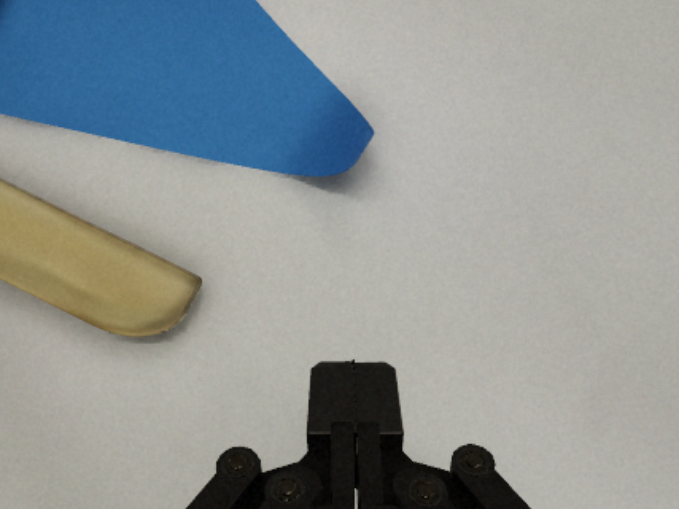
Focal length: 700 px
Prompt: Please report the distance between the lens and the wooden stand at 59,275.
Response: 23.6 cm

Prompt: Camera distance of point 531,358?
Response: 24.7 cm

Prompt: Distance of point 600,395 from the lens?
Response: 24.7 cm

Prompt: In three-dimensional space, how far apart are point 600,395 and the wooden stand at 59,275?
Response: 19.1 cm

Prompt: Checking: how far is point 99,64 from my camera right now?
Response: 24.6 cm

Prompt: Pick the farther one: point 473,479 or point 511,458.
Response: Point 511,458

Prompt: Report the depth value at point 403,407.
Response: 24.6 cm

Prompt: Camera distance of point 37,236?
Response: 23.6 cm

